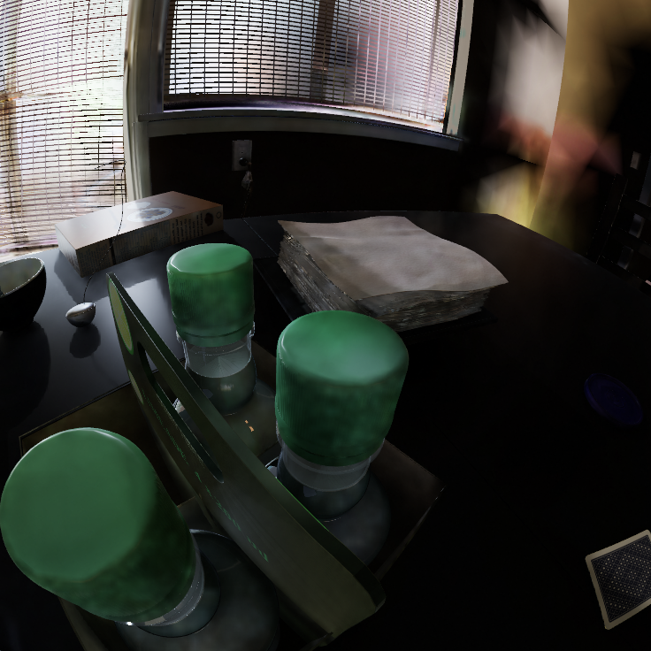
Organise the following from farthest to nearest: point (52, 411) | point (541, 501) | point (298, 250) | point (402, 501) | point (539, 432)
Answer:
1. point (298, 250)
2. point (539, 432)
3. point (52, 411)
4. point (541, 501)
5. point (402, 501)

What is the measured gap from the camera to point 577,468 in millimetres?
220

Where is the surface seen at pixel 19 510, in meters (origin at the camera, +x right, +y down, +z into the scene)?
(-0.038, 0.023, 0.026)

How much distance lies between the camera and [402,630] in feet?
0.422

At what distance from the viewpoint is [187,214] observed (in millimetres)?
533

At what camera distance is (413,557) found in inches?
6.61

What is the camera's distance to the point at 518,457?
0.233 metres

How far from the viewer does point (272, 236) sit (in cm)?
59.8

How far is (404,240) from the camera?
0.367 m

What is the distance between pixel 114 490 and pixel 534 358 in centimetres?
42.2

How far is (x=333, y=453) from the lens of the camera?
2.41 inches

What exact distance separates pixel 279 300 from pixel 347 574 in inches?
12.20

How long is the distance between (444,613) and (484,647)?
0.116ft

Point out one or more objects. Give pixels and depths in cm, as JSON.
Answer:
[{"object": "dark blue lid", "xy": [616, 394], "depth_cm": 29.2}, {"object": "long brown box", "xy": [197, 215], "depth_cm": 55.1}]

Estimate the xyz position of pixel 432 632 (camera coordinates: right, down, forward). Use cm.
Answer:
(6.0, 16.9, 12.6)

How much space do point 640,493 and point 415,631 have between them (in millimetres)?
247

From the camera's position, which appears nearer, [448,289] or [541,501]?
[541,501]

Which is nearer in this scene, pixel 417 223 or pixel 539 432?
pixel 539 432
